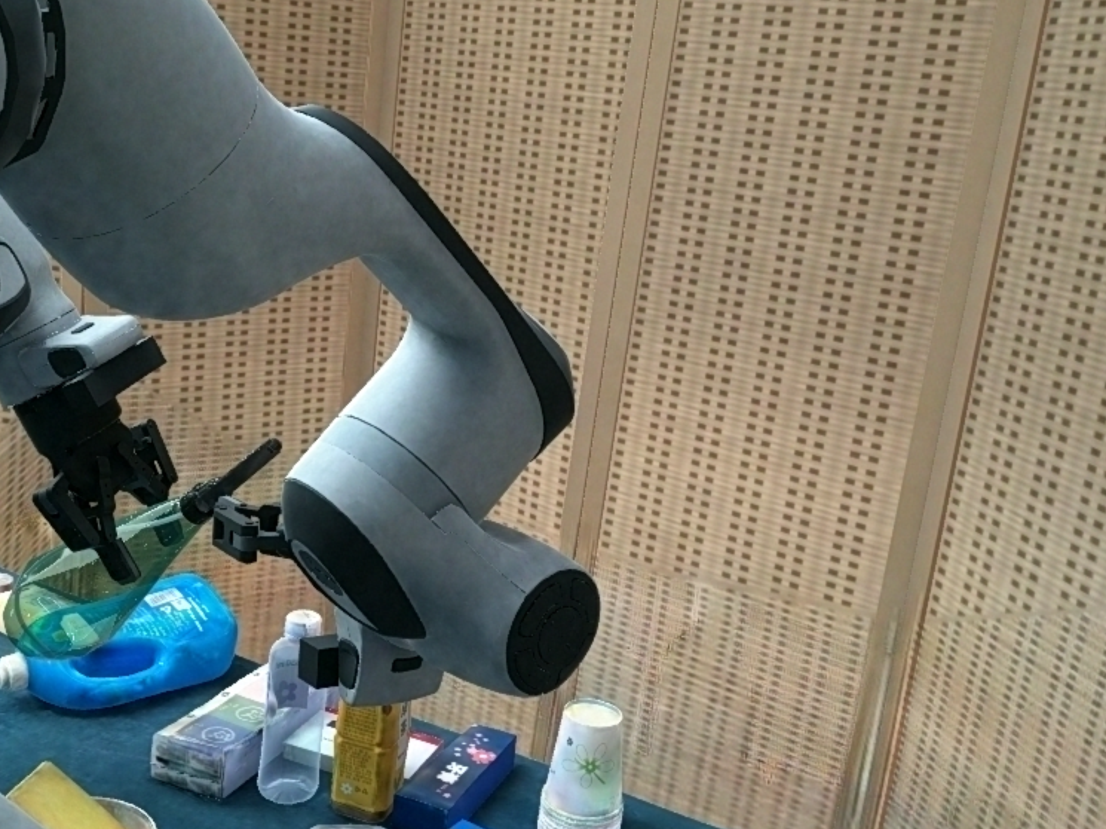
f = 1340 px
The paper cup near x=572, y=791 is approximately 6.2 cm in width.
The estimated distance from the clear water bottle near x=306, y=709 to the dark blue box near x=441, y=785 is 14.1 cm.
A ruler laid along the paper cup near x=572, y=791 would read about 10.6 cm.
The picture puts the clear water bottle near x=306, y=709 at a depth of 120.8 cm.
